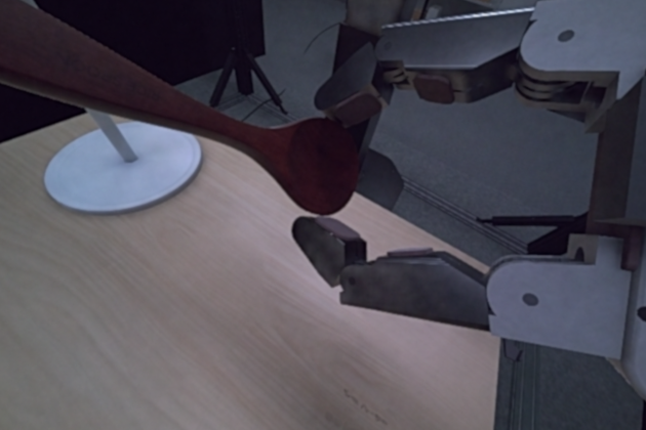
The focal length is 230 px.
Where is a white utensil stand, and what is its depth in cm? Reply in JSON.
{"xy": [82, 180], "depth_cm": 34.1}
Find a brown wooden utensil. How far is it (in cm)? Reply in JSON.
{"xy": [316, 149], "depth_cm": 17.5}
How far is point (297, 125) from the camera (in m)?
0.147
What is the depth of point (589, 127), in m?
0.105
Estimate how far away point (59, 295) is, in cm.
26.1
